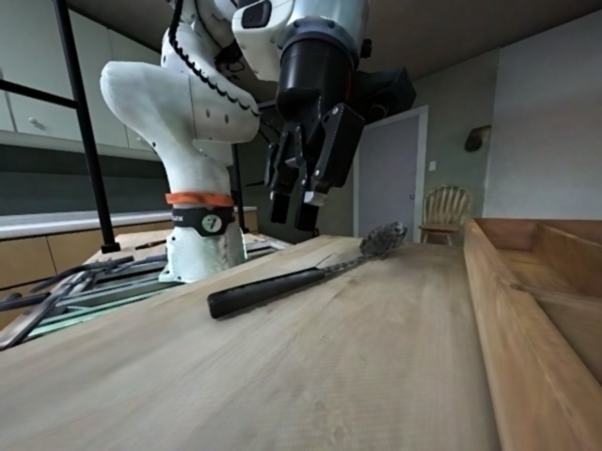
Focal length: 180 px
Judging by depth only, is the spoon @ [227, 299] nearer to the viewer than the spot at [300, 100]? Answer in JSON. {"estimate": true}
Judging by depth only, is the spot at [333, 85] nearer to the viewer than the spot at [470, 359]? Answer in JSON. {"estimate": false}
Judging by depth only, is the spot at [229, 92] nearer to the viewer than the spot at [210, 283]? Answer in JSON. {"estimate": false}
Judging by depth only, is the spot at [74, 94] nearer to the viewer than the spot at [441, 415]? Answer in JSON. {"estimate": false}
Give an estimate of the distance between the spot at [333, 85] and the spoon @ [227, 299]. [cm] Answer in JSON. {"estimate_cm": 20.9}
Give the 3D distance separating the spot at [470, 359] and the spot at [74, 94]. [cm] Answer in JSON. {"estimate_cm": 113.0}
